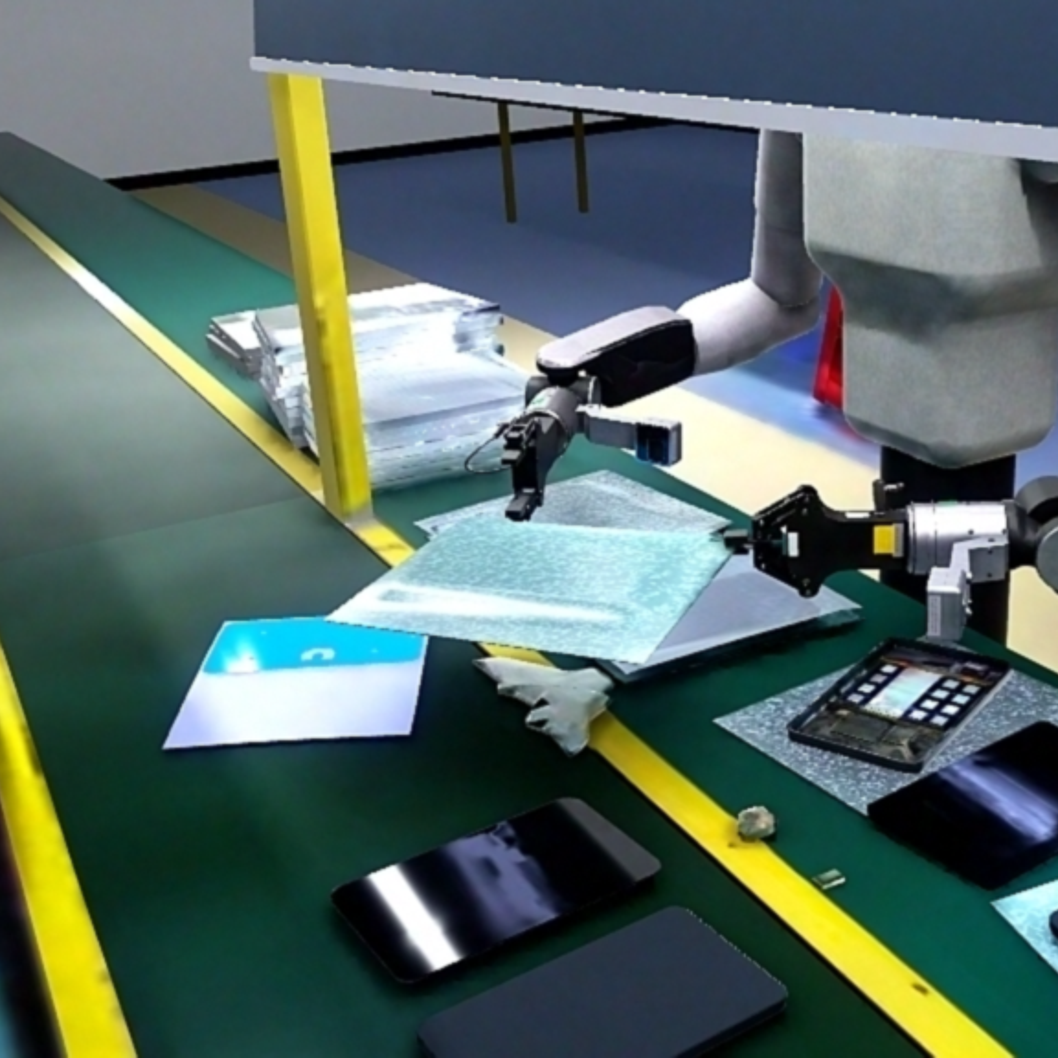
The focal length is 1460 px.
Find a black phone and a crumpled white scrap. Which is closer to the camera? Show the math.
Black phone: at (511, 864), depth ~ 100.1 cm
Crumpled white scrap: at (585, 693), depth ~ 123.5 cm
Depths: 100.1 < 123.5
Closer: black phone
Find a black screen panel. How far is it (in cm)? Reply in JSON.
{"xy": [1018, 796], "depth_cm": 104.5}
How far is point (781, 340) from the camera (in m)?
1.723
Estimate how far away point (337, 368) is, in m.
1.616
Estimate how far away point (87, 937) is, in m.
0.970
